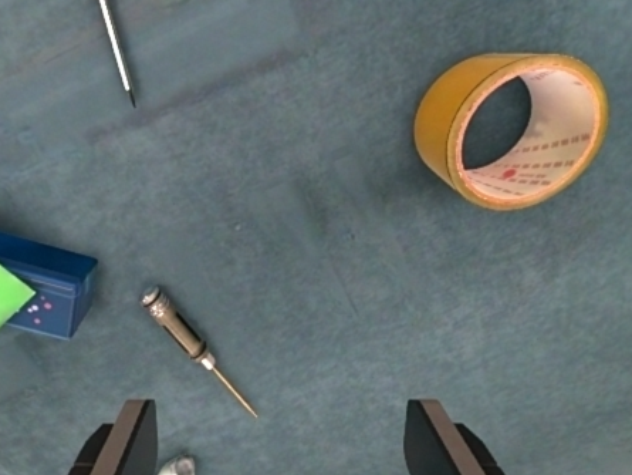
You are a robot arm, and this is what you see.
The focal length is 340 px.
Distance of the bronze-grey screwdriver at <185, 342> from the lens? Say it as you would aloud.

two hundred ninety-three millimetres

Which is at less depth: the spot at pixel <24, 123> or the dark blue box at <77, 268>?

the spot at pixel <24, 123>

How far away from the viewer does the spot at pixel <84, 12> sit? Say it as you would aloud.

one hundred seventy-two millimetres

Of the two, the spot at pixel <41, 471> and the spot at pixel <438, 123>, which is closest to the camera?

the spot at pixel <438, 123>

How much distance separates the camera from the yellow tape roll at <548, 159>? Say it as you would aloud.

two hundred forty-six millimetres

